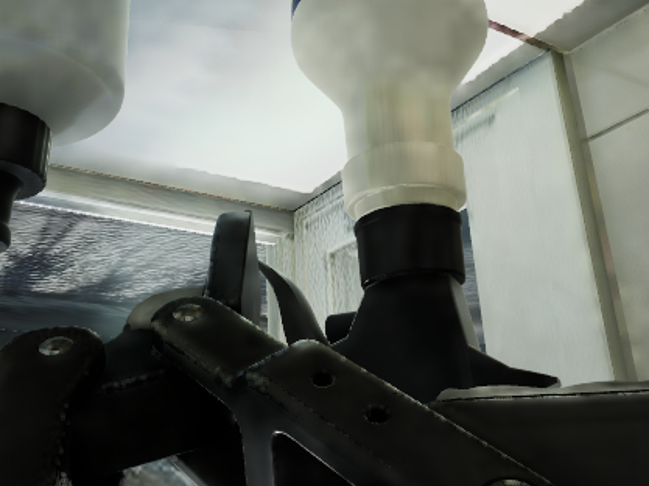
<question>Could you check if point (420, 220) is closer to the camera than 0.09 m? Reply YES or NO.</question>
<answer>NO</answer>
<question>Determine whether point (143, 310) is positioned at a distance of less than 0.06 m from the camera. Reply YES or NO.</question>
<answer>NO</answer>
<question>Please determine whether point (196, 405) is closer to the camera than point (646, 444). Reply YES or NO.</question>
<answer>NO</answer>
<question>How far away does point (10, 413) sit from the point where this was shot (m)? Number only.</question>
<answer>0.095</answer>
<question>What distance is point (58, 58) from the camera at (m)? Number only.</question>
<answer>0.163</answer>
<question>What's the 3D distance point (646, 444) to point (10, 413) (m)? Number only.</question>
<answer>0.077</answer>
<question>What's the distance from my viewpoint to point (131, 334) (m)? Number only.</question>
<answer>0.120</answer>
